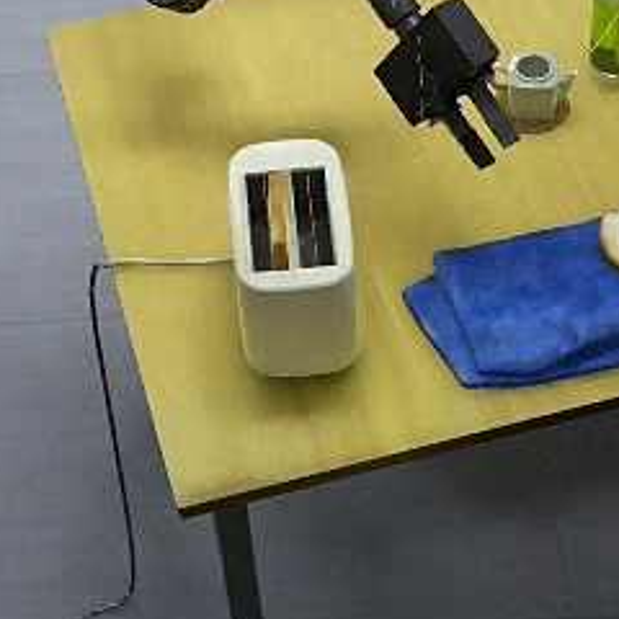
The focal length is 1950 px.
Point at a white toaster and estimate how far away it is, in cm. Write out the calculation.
Pixel: (292, 336)
Endpoints: (282, 142), (305, 373)
Size in pixels = √((305 - 282)² + (373 - 142)²) = 232 px
Actual size ≈ 27.0 cm
Depth = focal length · actual size / size in pixels = 1950 · 27.0 / 232 = 226.9 cm
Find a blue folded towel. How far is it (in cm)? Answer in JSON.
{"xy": [522, 284], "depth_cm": 228.7}
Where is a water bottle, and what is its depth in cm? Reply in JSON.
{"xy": [609, 58], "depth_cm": 250.0}
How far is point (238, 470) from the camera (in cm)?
219.0
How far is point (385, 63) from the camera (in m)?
2.285
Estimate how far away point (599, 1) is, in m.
2.447
